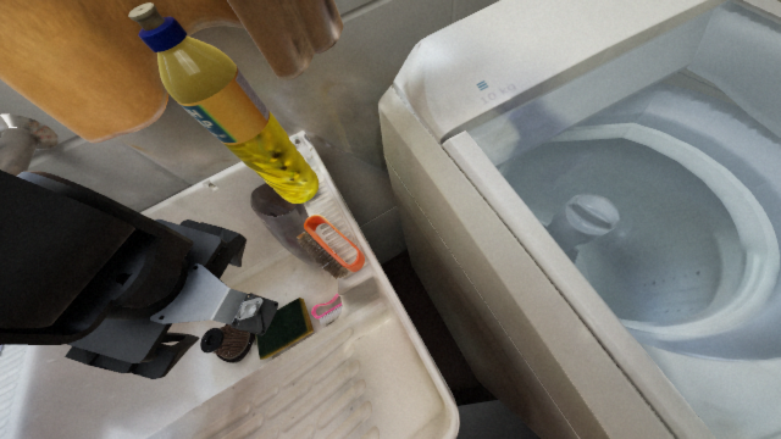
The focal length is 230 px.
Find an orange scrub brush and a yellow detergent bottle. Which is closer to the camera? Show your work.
Orange scrub brush: at (317, 244), depth: about 30.0 cm
Yellow detergent bottle: at (241, 118), depth: about 22.2 cm
Comparison: 22.2 < 30.0
Closer to the camera: yellow detergent bottle
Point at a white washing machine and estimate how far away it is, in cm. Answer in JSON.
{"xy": [500, 288], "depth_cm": 24.5}
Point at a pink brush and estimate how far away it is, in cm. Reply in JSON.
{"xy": [334, 312], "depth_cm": 50.4}
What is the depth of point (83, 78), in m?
0.191
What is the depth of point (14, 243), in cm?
9.8
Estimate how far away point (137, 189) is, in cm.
35.3
